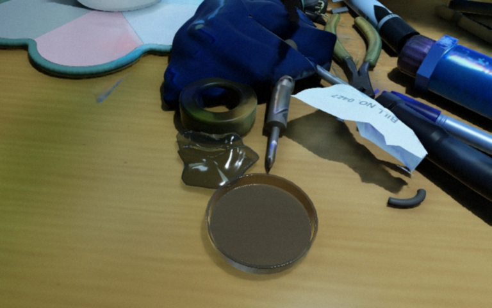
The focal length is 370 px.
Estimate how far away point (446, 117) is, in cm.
22.1
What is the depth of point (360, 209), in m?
0.18
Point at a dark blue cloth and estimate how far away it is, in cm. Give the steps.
Location: (207, 37)
Edges: (171, 55), (335, 35)
Apparent span = √((335 - 171)² + (55 - 35)²) = 165 px
Real span ≈ 11.5 cm
Distance from the camera = focal length × real span / apparent span = 370 × 11.5 / 165 = 25.8 cm
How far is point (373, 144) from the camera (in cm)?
21.9
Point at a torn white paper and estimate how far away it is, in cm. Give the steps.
Location: (380, 133)
Edges: (317, 87), (424, 156)
Apparent span = √((424 - 317)² + (156 - 87)²) = 127 px
Real span ≈ 7.1 cm
Distance from the camera = focal length × real span / apparent span = 370 × 7.1 / 127 = 20.7 cm
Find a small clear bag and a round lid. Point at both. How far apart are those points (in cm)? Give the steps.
Small clear bag: pixel (209, 160), depth ≈ 19.1 cm
Round lid: pixel (275, 217), depth ≈ 17.7 cm
Difference across the image ≈ 4.3 cm
Depth difference = 19.1 - 17.7 = 1.4 cm
Straight-line distance = √(difference across the image² + depth difference²) = √(4.3² + 1.4²) = 4.5 cm
